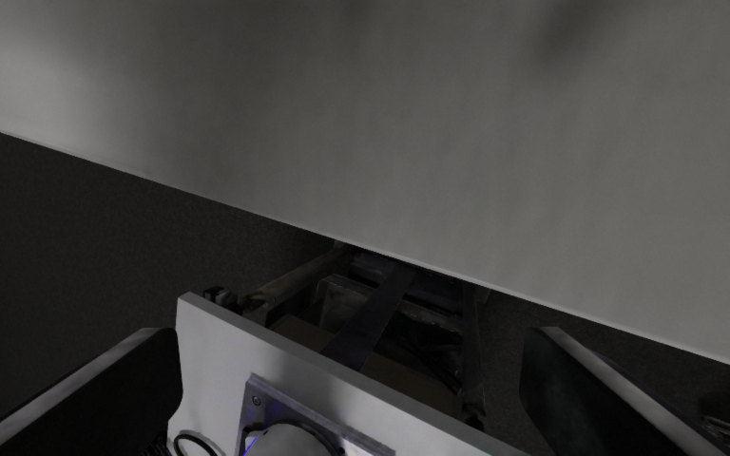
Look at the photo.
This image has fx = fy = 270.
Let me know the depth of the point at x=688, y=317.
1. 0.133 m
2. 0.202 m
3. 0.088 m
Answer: 1.
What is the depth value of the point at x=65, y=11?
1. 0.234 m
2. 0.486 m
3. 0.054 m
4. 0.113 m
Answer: 1.
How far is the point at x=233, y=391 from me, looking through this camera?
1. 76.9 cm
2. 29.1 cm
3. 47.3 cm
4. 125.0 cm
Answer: 3.
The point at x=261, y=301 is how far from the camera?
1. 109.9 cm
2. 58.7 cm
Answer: 2.
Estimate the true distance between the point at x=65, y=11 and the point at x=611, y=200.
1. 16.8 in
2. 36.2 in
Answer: 1.
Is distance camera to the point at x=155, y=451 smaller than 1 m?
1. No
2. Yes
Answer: 2.
